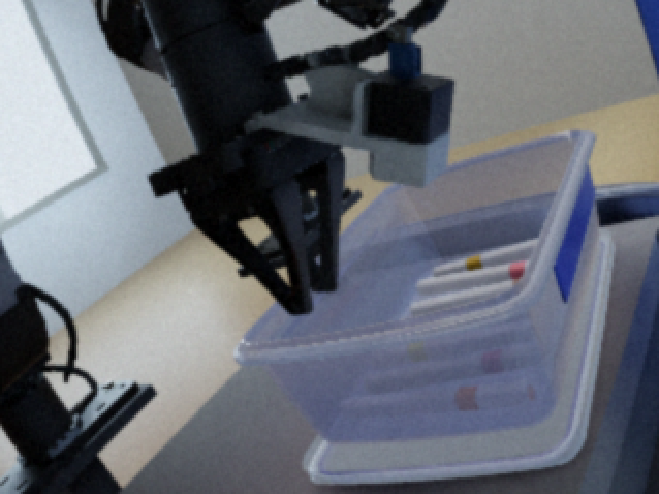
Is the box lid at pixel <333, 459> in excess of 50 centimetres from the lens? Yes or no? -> No.
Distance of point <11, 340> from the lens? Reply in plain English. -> It's roughly 50.9 centimetres from the lens.
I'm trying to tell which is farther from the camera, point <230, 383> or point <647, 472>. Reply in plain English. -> point <230, 383>
